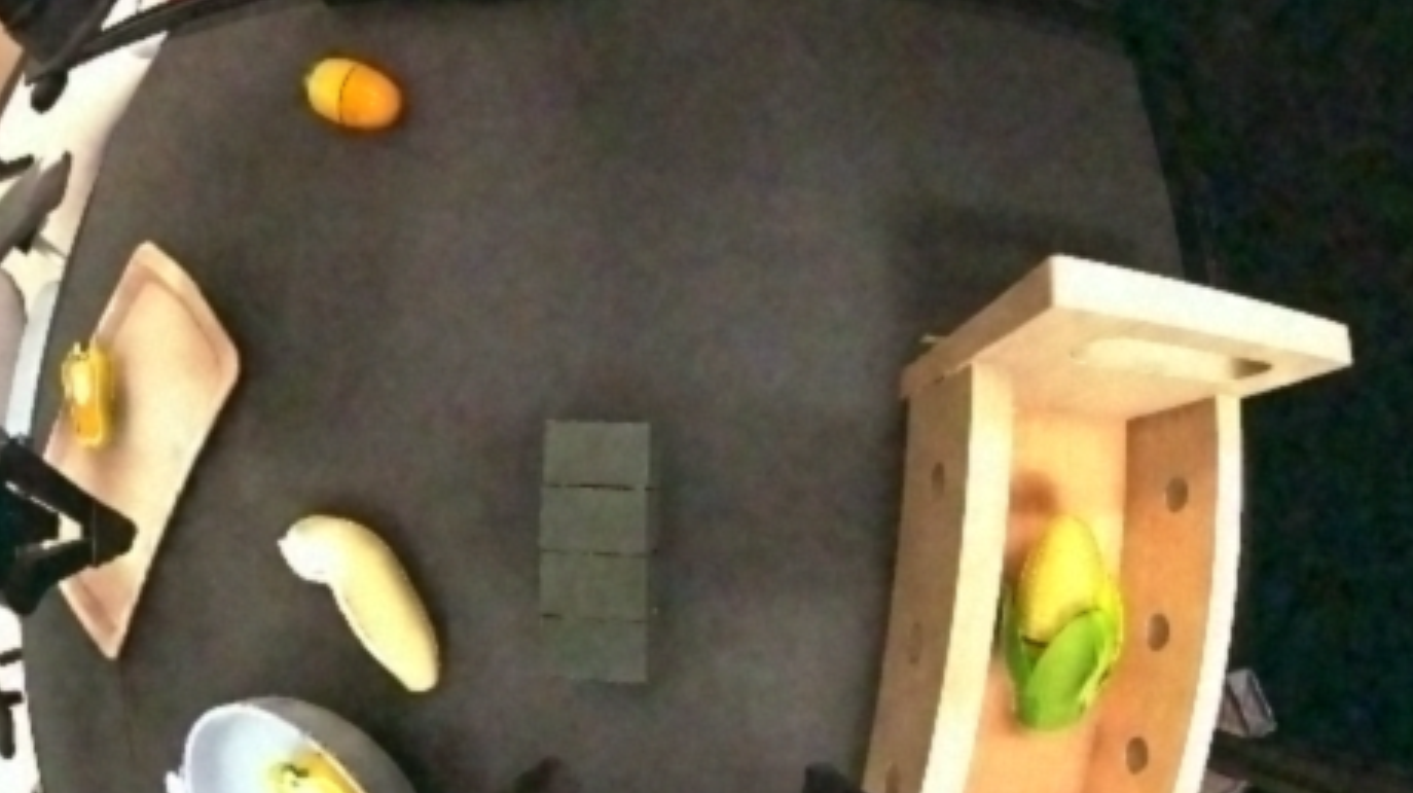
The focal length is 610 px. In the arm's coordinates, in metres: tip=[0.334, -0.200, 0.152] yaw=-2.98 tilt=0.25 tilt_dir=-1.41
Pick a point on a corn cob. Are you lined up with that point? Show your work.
Corn cob: at (1022, 698)
Going straight down, the gripper lands at: (700, 683)
Offset right in the image ~ 0.117 m
Offset up in the image ~ -0.007 m
Image right, in the arm's axes = (cos(yaw), sin(yaw)) = (cos(-2.98), sin(-2.98)) = (-0.987, -0.161)
Image up, in the arm's axes = (-sin(yaw), cos(yaw)) = (0.161, -0.987)
Move = offset right * image right + offset up * image up = 0.117 * (-0.987, -0.161) + (-0.007) * (0.161, -0.987) = (-0.117, -0.012) m
New position = tip + move = (0.334, -0.200) + (-0.117, -0.012) = (0.217, -0.212) m
Length of the move = sqrt((-0.117)**2 + (-0.012)**2) = 0.118 m
Lined up (within 0.02 m)? 0.118 >= 0.02, so no
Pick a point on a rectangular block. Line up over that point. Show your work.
Rectangular block: at (627, 526)
Going straight down, the gripper lands at: (700, 683)
Offset right in the image ~ -0.023 m
Offset up in the image ~ 0.065 m
Image right, in the arm's axes = (cos(yaw), sin(yaw)) = (cos(-2.98), sin(-2.98)) = (-0.987, -0.161)
Image up, in the arm's axes = (-sin(yaw), cos(yaw)) = (0.161, -0.987)
Move = offset right * image right + offset up * image up = -0.023 * (-0.987, -0.161) + 0.065 * (0.161, -0.987) = (0.033, -0.060) m
New position = tip + move = (0.334, -0.200) + (0.033, -0.060) = (0.367, -0.260) m
Length of the move = sqrt(0.033**2 + (-0.060)**2) = 0.068 m
Already lined up (within 0.02 m)? 0.068 >= 0.02, so no
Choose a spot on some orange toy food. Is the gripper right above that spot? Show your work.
Orange toy food: at (368, 94)
Going straight down, the gripper lands at: (700, 683)
Offset right in the image ~ -0.165 m
Offset up in the image ~ 0.257 m
Image right, in the arm's axes = (cos(yaw), sin(yaw)) = (cos(-2.98), sin(-2.98)) = (-0.987, -0.161)
Image up, in the arm's axes = (-sin(yaw), cos(yaw)) = (0.161, -0.987)
Move = offset right * image right + offset up * image up = -0.165 * (-0.987, -0.161) + 0.257 * (0.161, -0.987) = (0.204, -0.227) m
New position = tip + move = (0.334, -0.200) + (0.204, -0.227) = (0.538, -0.427) m
Length of the move = sqrt(0.204**2 + (-0.227)**2) = 0.305 m
Lined up (within 0.02 m)? 0.305 >= 0.02, so no
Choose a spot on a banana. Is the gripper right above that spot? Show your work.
Banana: at (393, 615)
Going straight down, the gripper lands at: (700, 683)
Offset right in the image ~ -0.115 m
Offset up in the image ~ 0.024 m
Image right, in the arm's axes = (cos(yaw), sin(yaw)) = (cos(-2.98), sin(-2.98)) = (-0.987, -0.161)
Image up, in the arm's axes = (-sin(yaw), cos(yaw)) = (0.161, -0.987)
Move = offset right * image right + offset up * image up = -0.115 * (-0.987, -0.161) + 0.024 * (0.161, -0.987) = (0.117, -0.005) m
New position = tip + move = (0.334, -0.200) + (0.117, -0.005) = (0.451, -0.205) m
Length of the move = sqrt(0.117**2 + (-0.005)**2) = 0.117 m
Lined up (within 0.02 m)? 0.117 >= 0.02, so no
